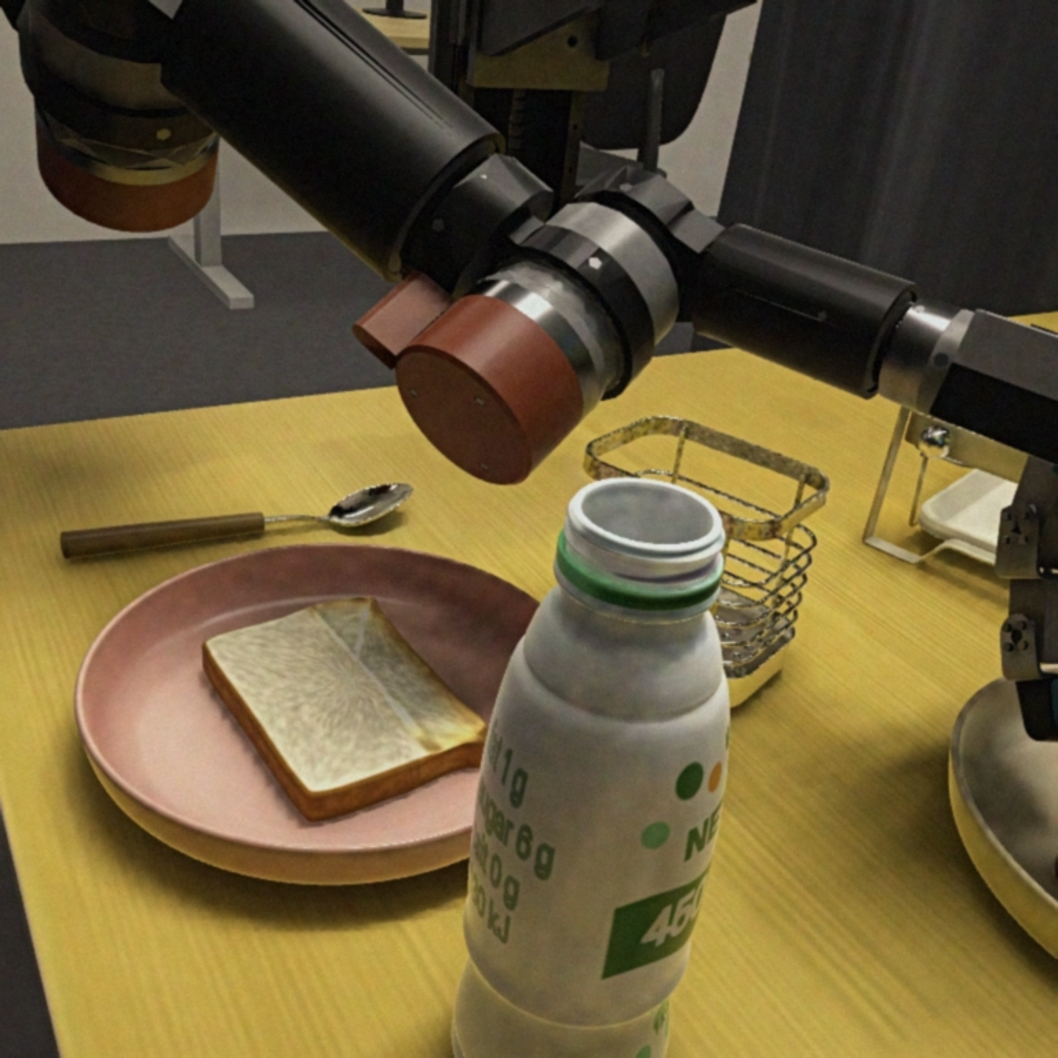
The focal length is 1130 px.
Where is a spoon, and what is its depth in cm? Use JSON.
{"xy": [106, 537], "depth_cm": 58.3}
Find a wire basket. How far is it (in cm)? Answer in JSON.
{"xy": [750, 648], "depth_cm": 56.9}
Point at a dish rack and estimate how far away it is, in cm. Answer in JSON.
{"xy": [919, 434], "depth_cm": 65.7}
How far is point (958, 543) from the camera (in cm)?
65.3
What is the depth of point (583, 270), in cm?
43.2
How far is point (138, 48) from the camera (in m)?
0.49
